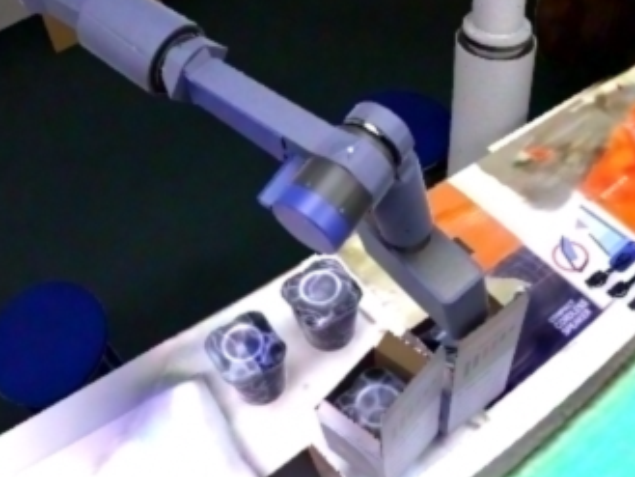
<question>What distance is there between pixel (300, 375) and the product box seen at (491, 336) in cm? Answer in JSON.</question>
<answer>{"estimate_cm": 29.7}</answer>
<question>Need depth of the product box seen at (491, 336) from the camera. (in cm) Answer in JSON.</question>
<answer>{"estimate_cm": 56.0}</answer>
<question>How long would a straight line from pixel (568, 43) to pixel (253, 454) be in cm? Answer in JSON.</question>
<answer>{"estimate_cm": 209.0}</answer>
<question>Estimate the true distance between pixel (242, 470) and pixel (315, 132). (in cm) Answer in JSON.</question>
<answer>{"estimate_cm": 46.2}</answer>
<question>I want to know how far pixel (253, 454) is from the camera. (in cm) Answer in JSON.</question>
<answer>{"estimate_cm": 71.4}</answer>
<question>Tell which is farther away: pixel (300, 375) or pixel (398, 167). Answer in JSON.</question>
<answer>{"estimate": "pixel (300, 375)"}</answer>
<question>Depth order question: does pixel (568, 43) come after pixel (315, 132) going away from the camera? Answer in JSON.</question>
<answer>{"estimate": true}</answer>
<question>Checking: how far is pixel (70, 416) from my camera right now in cm? Answer in JSON.</question>
<answer>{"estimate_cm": 76.9}</answer>
